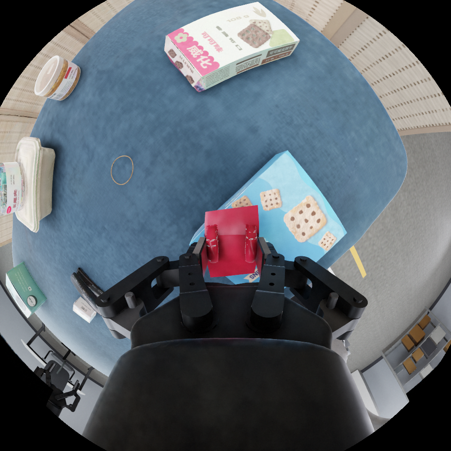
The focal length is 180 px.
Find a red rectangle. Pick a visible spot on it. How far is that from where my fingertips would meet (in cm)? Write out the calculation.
Where the fingertips would meet: pixel (231, 249), depth ~ 15.5 cm
Red rectangle: pixel (232, 258), depth ~ 16.1 cm
Ahead = object depth - fingertip depth = 16.1 - 15.5 = 0.6 cm
Right of the fingertips ~ 0.1 cm
Down from the fingertips ~ 0.9 cm
Straight-line distance = sqrt(ahead**2 + right**2 + down**2) = sqrt(0.6**2 + 0.1**2 + 0.9**2) = 1.1 cm
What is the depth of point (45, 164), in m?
0.191
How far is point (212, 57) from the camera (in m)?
0.141
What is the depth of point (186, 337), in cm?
5.4
